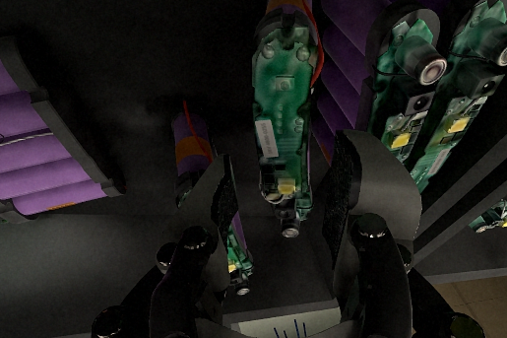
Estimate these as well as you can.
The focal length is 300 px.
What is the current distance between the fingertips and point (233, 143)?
0.11 metres
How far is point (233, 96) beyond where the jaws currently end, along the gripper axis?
0.09 metres
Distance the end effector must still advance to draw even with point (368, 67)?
0.03 metres
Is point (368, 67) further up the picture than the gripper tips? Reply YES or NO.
YES
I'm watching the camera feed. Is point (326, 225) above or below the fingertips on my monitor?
below
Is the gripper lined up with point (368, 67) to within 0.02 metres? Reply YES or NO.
NO
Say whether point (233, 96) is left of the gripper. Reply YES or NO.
YES
